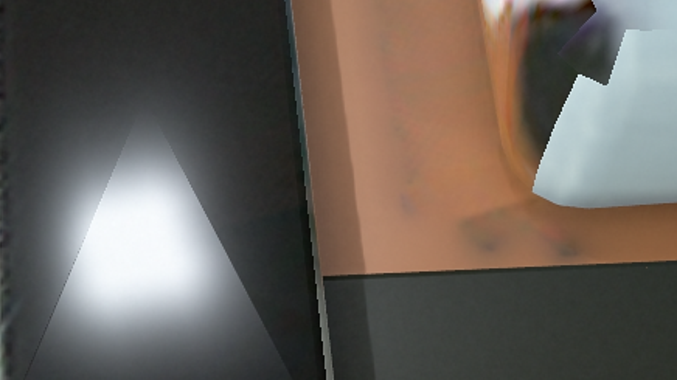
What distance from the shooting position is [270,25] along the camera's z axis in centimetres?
36.1

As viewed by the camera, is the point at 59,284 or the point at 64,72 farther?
the point at 64,72

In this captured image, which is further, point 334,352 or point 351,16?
point 351,16

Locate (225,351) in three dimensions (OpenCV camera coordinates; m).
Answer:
(-0.023, 0.033, 0.319)

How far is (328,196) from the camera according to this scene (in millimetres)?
350

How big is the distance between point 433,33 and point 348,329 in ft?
0.268

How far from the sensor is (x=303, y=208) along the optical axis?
338mm

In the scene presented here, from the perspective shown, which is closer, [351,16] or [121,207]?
[121,207]

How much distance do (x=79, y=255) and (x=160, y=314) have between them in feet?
0.071

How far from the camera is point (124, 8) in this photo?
360 millimetres

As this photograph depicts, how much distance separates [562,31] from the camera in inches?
12.88

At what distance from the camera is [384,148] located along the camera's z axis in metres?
0.358

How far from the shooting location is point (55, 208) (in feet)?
1.089

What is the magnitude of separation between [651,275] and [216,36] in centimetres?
11.1

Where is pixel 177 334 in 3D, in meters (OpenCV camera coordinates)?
(-0.033, 0.029, 0.320)

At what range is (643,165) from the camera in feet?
1.117

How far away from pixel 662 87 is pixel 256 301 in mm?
94
